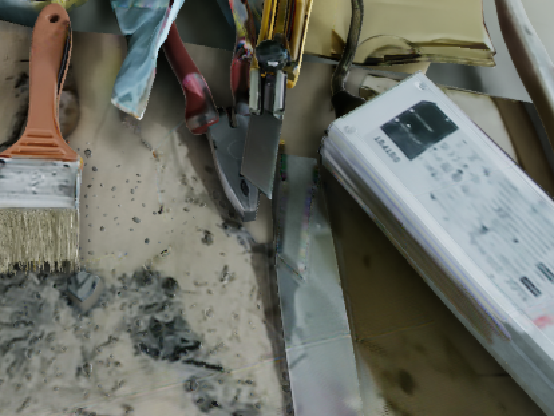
<question>From where the camera sits, does point (78, 163) lie nearer than the white electronic box seen at (505, 269)?</question>
<answer>No.</answer>
<question>quick q: the yellow box cutter seen at (265, 86) under 8.2 inches from the cam?</question>
<answer>No.</answer>
<question>Relative to the camera, is the hammer seen at (510, 16) nearer than the orange handled paint brush seen at (42, 225)?</question>
<answer>No.</answer>
